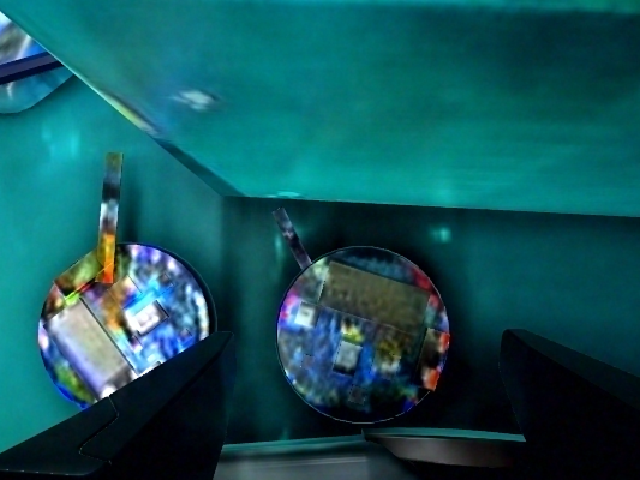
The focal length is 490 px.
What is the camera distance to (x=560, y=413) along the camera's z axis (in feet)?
0.274

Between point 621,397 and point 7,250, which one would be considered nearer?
point 621,397

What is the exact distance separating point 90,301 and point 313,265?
0.194 ft

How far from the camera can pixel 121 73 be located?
61 millimetres

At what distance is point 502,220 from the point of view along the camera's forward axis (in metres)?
0.140

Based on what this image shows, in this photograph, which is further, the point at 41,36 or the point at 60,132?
the point at 60,132

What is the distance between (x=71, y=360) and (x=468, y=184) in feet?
0.350

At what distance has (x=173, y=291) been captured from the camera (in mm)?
129

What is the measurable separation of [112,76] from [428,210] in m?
0.098

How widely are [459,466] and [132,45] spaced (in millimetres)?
110

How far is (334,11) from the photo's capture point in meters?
0.045

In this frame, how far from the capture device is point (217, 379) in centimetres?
9.1

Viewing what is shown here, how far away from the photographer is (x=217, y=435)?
0.301ft

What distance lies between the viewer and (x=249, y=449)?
0.113m

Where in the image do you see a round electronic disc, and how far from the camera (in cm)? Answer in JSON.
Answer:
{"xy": [378, 313], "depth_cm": 12.5}

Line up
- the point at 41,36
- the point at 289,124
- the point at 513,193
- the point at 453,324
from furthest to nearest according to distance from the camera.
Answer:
the point at 453,324
the point at 513,193
the point at 289,124
the point at 41,36

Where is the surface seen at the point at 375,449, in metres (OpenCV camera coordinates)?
(0.012, 0.047, 0.110)

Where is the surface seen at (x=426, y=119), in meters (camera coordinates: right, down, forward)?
(0.015, -0.017, 0.070)
